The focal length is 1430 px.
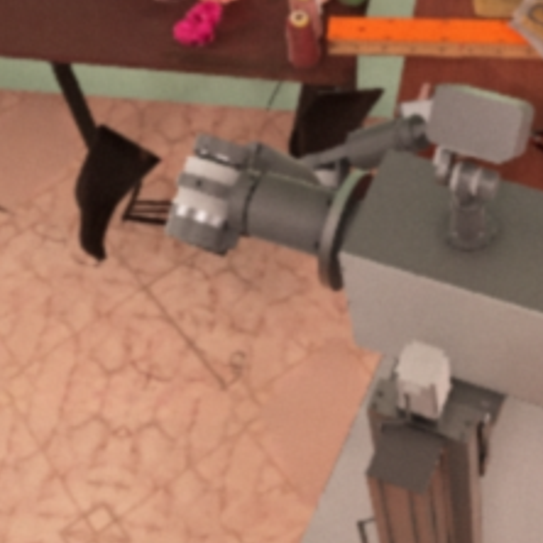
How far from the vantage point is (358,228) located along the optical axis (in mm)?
1812

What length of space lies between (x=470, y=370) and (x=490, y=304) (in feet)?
0.655

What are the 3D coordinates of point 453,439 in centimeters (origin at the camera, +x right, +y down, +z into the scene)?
(23.2, 21.2, 182.3)

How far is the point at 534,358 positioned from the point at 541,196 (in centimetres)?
20.5

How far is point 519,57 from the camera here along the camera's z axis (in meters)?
2.457

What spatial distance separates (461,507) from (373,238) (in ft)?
1.474

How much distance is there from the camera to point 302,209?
1.899 metres

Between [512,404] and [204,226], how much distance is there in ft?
3.059

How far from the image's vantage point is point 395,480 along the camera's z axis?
5.954 ft

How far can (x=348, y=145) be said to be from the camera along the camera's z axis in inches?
85.72

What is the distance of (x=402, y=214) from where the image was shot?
1815 millimetres

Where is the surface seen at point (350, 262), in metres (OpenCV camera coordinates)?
(0.101, -0.011, 1.805)

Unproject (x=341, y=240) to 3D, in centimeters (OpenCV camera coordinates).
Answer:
(9.2, -4.0, 188.2)

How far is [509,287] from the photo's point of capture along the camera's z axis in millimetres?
1739

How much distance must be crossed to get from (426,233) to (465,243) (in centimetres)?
5.3

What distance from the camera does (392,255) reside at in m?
1.785

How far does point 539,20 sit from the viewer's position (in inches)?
96.43
